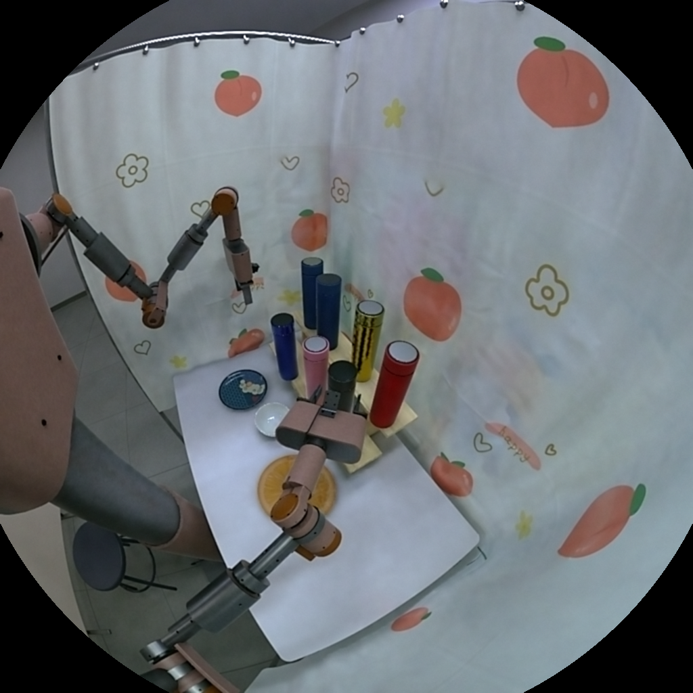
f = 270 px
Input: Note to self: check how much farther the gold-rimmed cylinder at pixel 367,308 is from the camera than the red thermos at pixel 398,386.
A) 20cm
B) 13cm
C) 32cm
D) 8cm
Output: D) 8cm
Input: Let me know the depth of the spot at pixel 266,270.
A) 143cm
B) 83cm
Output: B) 83cm
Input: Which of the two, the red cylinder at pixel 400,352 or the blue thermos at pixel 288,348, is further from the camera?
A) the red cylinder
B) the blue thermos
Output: B) the blue thermos
